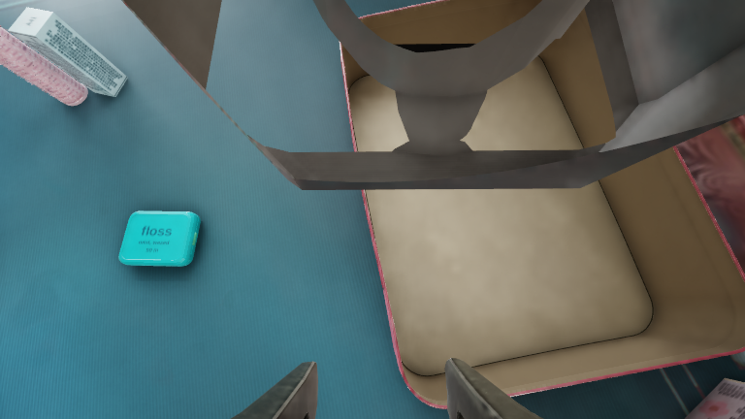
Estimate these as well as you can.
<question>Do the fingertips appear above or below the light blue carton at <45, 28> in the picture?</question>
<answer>The fingertips appear below the light blue carton at <45, 28> in the picture.</answer>
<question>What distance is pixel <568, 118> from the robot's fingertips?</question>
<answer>My estimate: 257 millimetres.</answer>
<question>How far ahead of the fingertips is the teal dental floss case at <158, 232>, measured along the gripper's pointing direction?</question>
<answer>Approximately 126 millimetres.</answer>
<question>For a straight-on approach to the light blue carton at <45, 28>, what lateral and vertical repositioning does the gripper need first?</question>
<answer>Roughly 244 millimetres to the left and 164 millimetres up.</answer>
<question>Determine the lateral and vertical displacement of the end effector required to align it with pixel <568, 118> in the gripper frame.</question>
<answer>In gripper coordinates, pointing the fingers straight at pixel <568, 118> calls for a shift of 164 millimetres to the right and 103 millimetres up.</answer>
